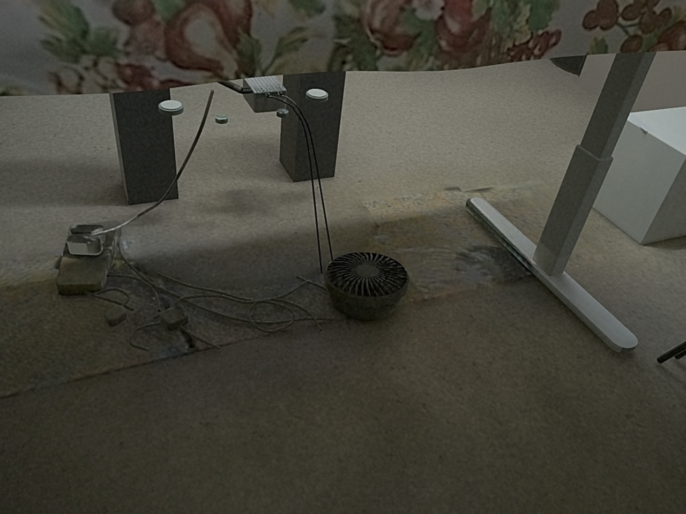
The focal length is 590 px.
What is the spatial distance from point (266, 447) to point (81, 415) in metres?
0.364

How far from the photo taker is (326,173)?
6.262 feet

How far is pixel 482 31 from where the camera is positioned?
61.6 centimetres

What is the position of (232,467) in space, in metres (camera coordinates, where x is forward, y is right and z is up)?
(1.094, -0.203, -0.389)

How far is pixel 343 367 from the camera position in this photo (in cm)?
131.0

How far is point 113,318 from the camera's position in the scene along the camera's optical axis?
1.323 m

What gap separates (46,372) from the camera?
3.990 feet

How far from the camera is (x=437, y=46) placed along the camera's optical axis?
0.605 meters

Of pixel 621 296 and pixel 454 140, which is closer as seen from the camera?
pixel 621 296

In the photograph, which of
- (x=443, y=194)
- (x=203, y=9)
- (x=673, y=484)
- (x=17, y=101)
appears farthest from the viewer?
(x=17, y=101)

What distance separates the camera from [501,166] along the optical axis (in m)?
2.108

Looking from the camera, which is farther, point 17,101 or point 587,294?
point 17,101

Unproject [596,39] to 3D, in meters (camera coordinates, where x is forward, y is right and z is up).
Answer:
(0.712, 0.304, 0.261)

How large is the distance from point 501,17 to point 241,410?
883mm

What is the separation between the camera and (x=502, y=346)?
141.2cm

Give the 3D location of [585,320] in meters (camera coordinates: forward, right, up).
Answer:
(1.483, 0.607, -0.160)

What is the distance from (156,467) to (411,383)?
0.545 meters

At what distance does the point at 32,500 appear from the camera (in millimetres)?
1009

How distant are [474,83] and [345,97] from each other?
65.9cm

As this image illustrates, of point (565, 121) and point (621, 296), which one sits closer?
point (621, 296)

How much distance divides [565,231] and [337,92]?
0.753 metres

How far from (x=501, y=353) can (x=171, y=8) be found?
1.131 m

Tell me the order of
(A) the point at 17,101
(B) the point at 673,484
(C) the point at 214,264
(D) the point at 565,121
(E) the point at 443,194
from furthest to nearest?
(D) the point at 565,121
(A) the point at 17,101
(E) the point at 443,194
(C) the point at 214,264
(B) the point at 673,484
